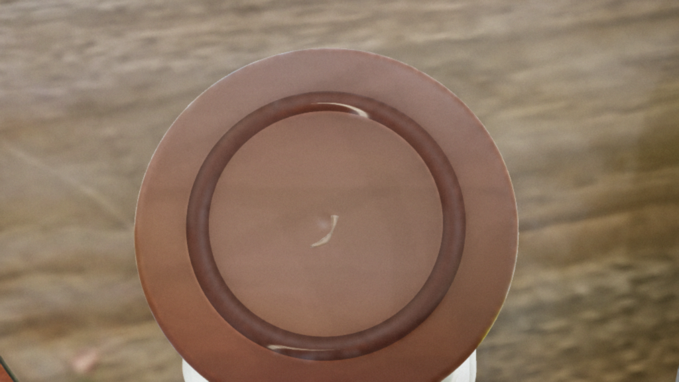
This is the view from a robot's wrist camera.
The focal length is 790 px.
The distance from the fingertips to pixel (x=254, y=111) is 3.0 cm.
With respect to the fingers, pixel (x=98, y=281) is located on the left.
Seen from the camera, pixel (x=98, y=281) lies at a depth of 19.7 cm.
Relative to the jaws, the side-to-side position of pixel (x=519, y=58) is 4.9 cm to the right.
The photo places pixel (x=519, y=58) at a depth of 21.2 cm.
